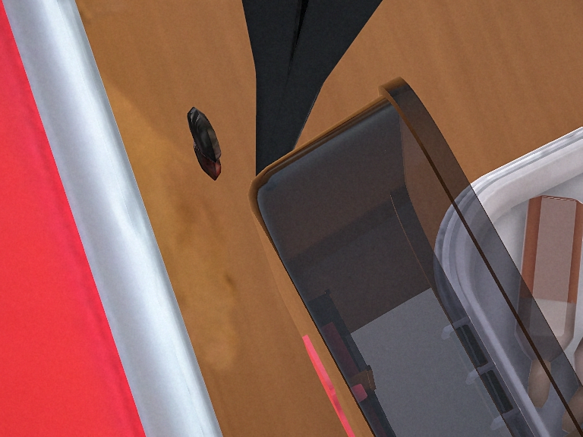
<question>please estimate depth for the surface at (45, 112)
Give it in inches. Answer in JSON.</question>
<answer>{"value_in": 22.5}</answer>
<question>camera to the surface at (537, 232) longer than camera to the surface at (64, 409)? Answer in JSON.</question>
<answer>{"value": true}</answer>
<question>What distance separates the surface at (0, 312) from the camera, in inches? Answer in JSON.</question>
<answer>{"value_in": 22.0}</answer>
